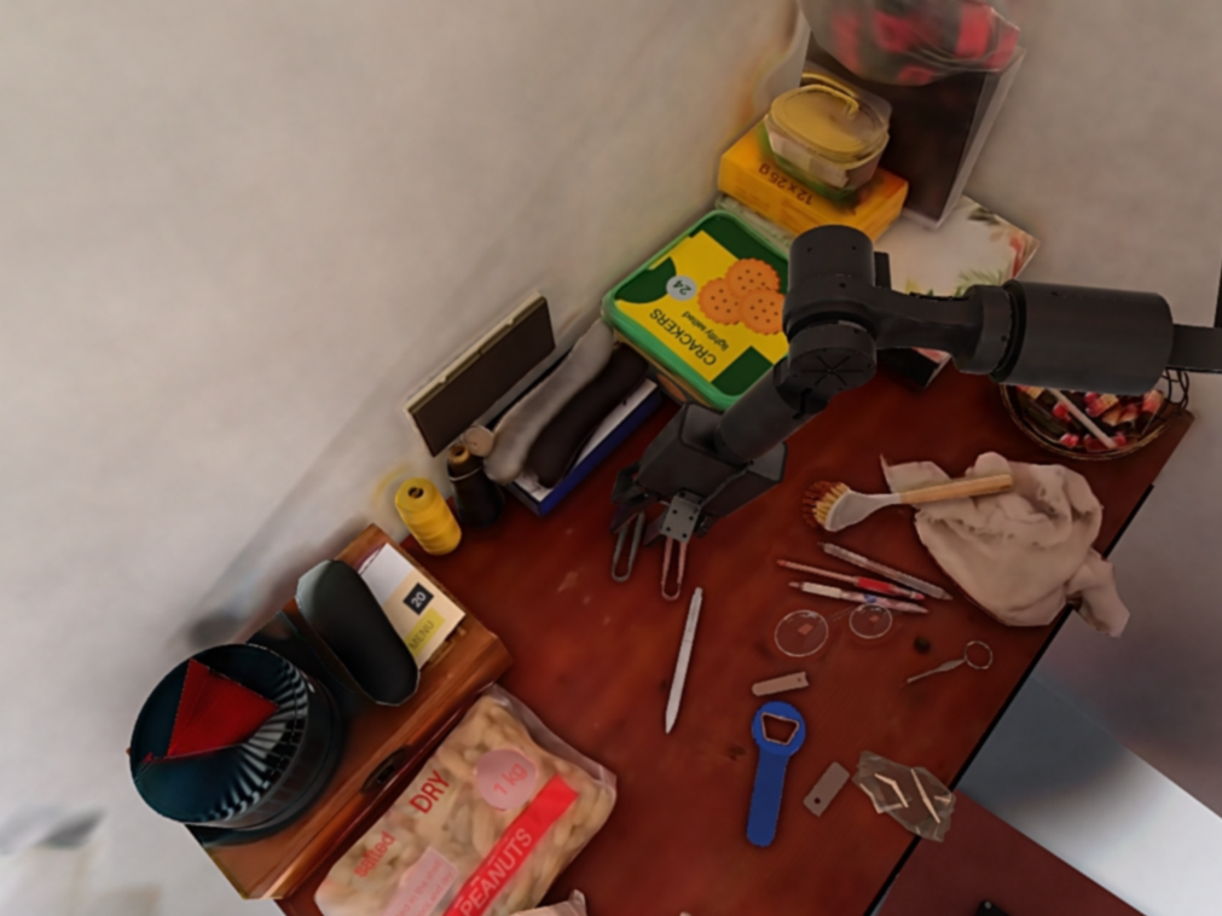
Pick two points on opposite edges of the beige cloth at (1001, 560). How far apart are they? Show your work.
True size: about 16.5 cm
Endpoints: (995, 618), (1013, 461)
Size in pixels = sqrt((1013 - 995)^2 + (618 - 461)^2) = 158 px
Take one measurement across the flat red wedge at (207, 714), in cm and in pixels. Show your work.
True size: about 6.6 cm
Endpoints: (178, 707), (260, 727)
Size in pixels = sqrt((260 - 178)^2 + (727 - 707)^2) = 84 px
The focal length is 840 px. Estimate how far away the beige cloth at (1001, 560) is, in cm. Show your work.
Depth = focal length * true size / size in pixels = 840 * 16.5 / 158 = 87.7 cm
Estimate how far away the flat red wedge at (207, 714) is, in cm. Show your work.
Depth = focal length * true size / size in pixels = 840 * 6.6 / 84 = 66.0 cm
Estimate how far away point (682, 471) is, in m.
0.700
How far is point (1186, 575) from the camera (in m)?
1.179
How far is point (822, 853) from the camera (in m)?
0.737
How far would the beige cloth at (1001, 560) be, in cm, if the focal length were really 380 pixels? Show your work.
Depth = focal length * true size / size in pixels = 380 * 16.5 / 158 = 39.7 cm
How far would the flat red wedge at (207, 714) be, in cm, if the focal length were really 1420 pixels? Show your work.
Depth = focal length * true size / size in pixels = 1420 * 6.6 / 84 = 111.6 cm
